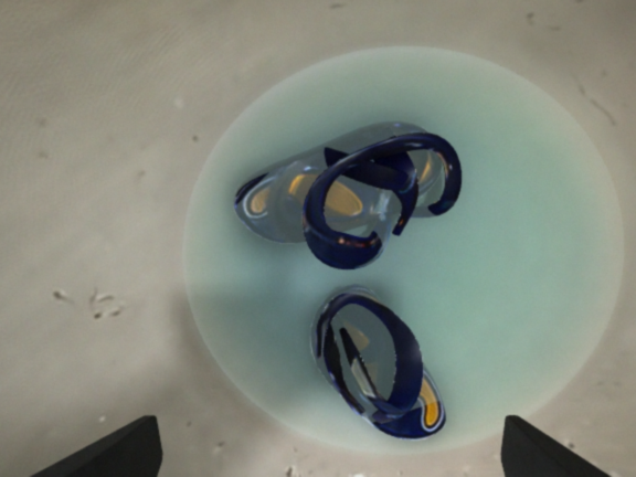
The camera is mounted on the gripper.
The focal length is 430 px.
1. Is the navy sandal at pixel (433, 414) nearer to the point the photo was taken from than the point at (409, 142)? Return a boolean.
False
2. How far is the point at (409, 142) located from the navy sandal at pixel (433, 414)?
8.1 in.
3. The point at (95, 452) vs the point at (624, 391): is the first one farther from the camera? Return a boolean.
False
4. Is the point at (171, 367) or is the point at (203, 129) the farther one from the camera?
The point at (171, 367).
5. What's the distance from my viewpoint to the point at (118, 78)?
8.0 in.
